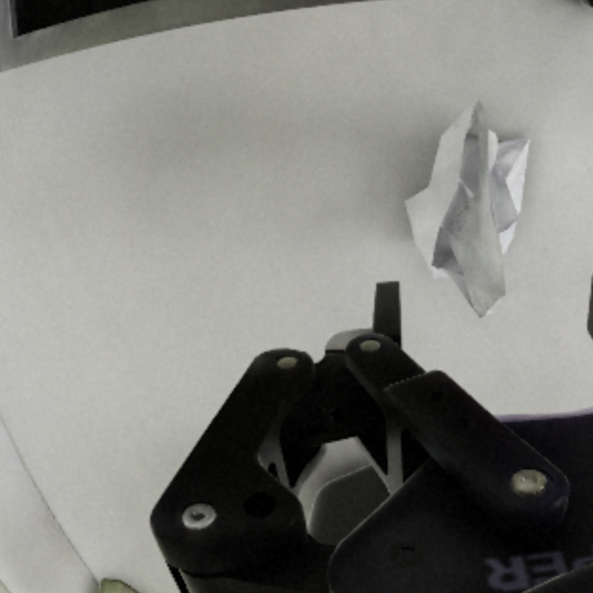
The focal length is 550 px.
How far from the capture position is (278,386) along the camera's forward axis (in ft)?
0.366

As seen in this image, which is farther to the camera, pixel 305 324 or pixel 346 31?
pixel 305 324

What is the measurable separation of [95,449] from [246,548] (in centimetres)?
39.6

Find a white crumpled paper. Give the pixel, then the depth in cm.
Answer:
(479, 219), 23.5 cm

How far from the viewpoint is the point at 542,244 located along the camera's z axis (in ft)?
0.975

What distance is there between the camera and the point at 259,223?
32.0 centimetres

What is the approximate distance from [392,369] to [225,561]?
0.053m

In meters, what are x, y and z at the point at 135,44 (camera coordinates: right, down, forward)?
(-0.099, -0.141, 0.287)

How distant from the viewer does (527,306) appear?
0.315m

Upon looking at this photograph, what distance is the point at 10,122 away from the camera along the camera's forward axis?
321 millimetres

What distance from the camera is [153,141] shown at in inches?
12.20

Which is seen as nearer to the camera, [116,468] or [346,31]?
[346,31]

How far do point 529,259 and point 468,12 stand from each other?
149 mm

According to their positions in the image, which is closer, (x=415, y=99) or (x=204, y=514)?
(x=204, y=514)

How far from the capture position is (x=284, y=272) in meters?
0.331

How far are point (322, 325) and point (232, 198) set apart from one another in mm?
96

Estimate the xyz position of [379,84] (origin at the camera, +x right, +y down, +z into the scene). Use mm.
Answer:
(42, -114, 275)

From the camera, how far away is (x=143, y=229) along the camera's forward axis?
1.098ft
